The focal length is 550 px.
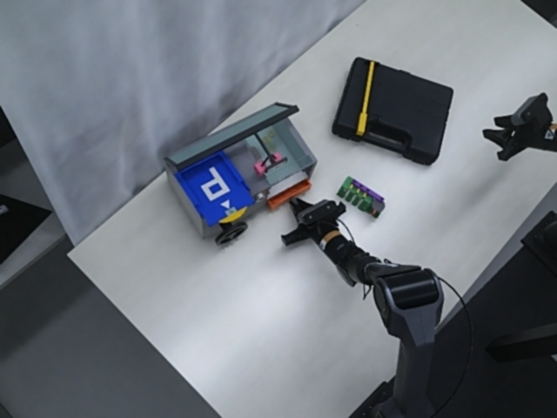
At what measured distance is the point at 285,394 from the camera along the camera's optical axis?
1.152 meters

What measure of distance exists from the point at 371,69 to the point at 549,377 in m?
0.938

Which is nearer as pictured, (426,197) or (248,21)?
(248,21)

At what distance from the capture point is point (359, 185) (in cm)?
126.3

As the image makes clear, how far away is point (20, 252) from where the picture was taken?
3.893 ft

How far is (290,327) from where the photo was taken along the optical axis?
1.200m

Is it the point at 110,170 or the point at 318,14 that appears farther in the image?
the point at 318,14

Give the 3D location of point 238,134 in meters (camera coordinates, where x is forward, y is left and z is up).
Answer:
(1.116, 0.081, 0.152)

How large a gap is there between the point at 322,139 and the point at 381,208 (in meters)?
0.242

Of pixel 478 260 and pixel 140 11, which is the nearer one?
pixel 140 11

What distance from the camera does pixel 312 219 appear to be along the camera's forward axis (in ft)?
3.703

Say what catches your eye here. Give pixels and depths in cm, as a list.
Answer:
- blue parking panel (231,193): 112.7 cm
- black case (403,107): 135.2 cm
- grey open box (264,137): 120.9 cm

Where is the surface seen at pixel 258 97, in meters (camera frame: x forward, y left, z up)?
(1.384, 0.052, 0.281)

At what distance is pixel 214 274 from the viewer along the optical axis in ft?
4.006

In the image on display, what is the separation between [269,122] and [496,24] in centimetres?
83.3

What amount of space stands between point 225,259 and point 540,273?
2.434 ft

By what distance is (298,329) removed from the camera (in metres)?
1.201

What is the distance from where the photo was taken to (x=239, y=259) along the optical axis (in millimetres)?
1239
